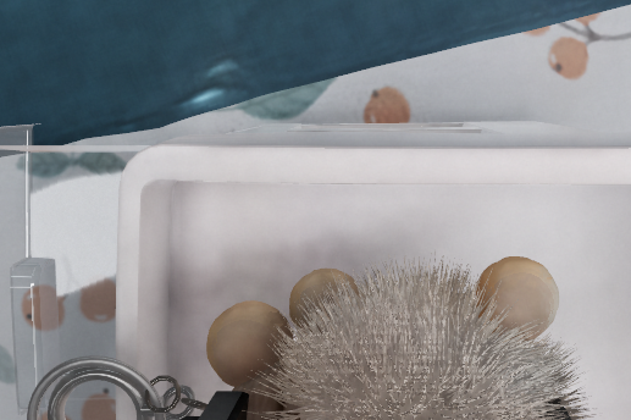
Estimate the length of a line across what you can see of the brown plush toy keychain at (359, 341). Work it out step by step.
Actual span: about 6.7 cm
Edges: (207, 341), (552, 341)
Span in pixels = 552 - 207 = 345 px
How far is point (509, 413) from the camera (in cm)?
12.8
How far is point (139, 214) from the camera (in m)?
0.187
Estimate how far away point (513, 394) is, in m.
0.129
